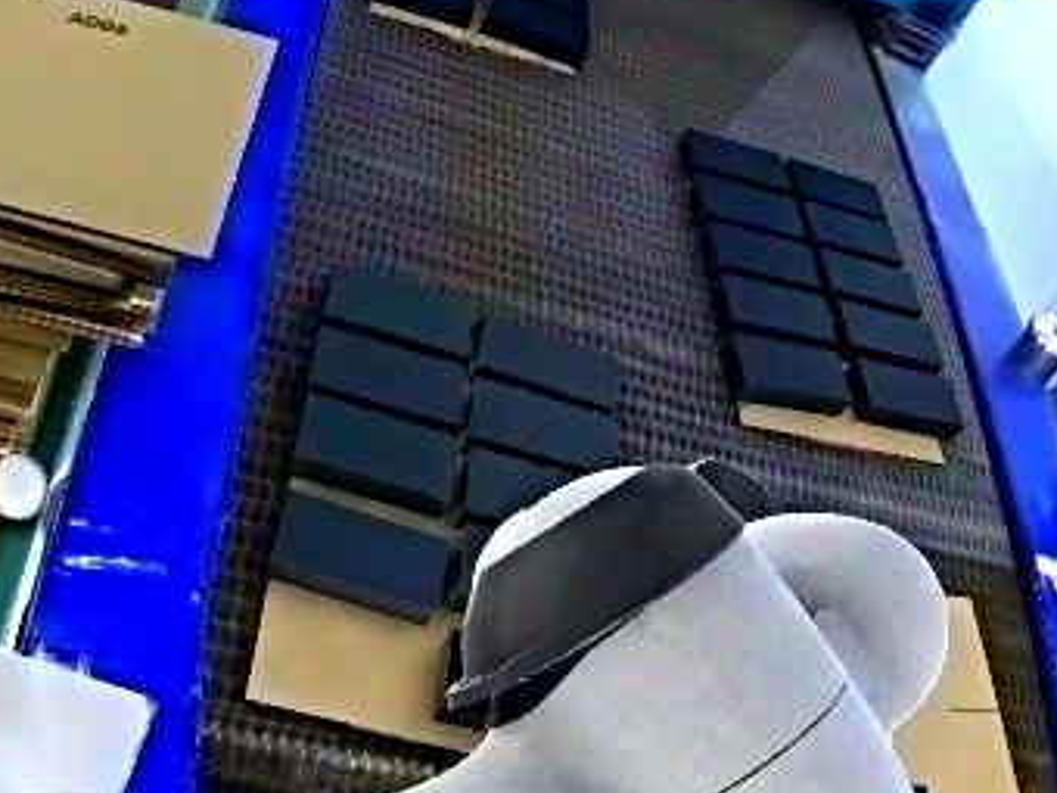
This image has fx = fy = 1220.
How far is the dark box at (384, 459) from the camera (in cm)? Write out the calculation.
Physical size ≈ 15.5 cm
Endpoints: (295, 432), (453, 480)
Size in pixels = sqrt((453 - 295)^2 + (480 - 432)^2) = 165 px
Distance from the camera = focal length * physical size / size in pixels = 1220 * 15.5 / 165 = 114.6 cm
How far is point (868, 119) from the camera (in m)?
1.907
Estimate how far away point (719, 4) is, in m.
1.979
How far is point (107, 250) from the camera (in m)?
0.893
